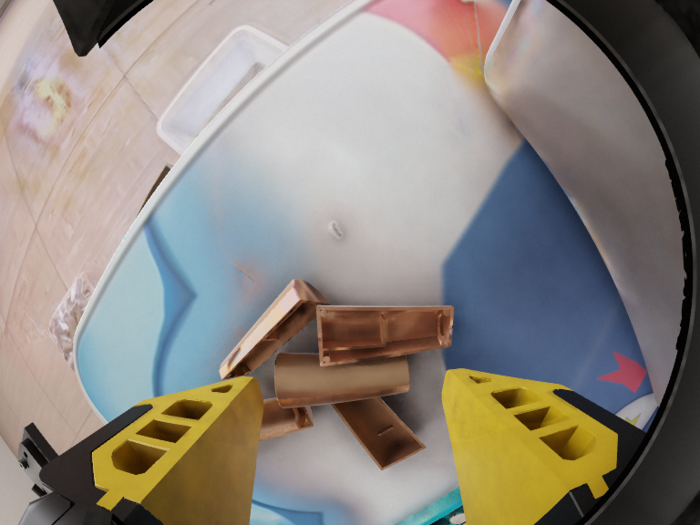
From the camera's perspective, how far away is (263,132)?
0.106 m

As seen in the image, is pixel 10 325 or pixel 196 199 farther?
pixel 10 325

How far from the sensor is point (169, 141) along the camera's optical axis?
50.8 cm

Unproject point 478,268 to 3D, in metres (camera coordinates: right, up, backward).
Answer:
(0.049, -0.002, -0.110)

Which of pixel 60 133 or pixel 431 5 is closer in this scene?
pixel 431 5

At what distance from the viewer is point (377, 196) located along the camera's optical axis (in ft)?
0.354

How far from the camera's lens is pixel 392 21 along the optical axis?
0.325ft

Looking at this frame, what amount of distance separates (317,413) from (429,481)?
0.070 m

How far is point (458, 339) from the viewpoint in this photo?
114mm

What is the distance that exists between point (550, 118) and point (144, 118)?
2.835ft

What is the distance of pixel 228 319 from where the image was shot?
0.115 meters

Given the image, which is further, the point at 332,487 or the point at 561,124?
the point at 332,487

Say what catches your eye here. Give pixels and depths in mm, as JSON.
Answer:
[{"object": "casing", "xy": [375, 424], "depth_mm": 117}]

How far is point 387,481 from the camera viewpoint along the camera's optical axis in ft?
0.404

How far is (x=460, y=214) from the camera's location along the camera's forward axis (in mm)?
108

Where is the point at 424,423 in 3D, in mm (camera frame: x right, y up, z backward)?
(32, -69, -119)

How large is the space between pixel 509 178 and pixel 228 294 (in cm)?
11.9

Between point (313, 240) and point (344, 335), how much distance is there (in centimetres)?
3.6
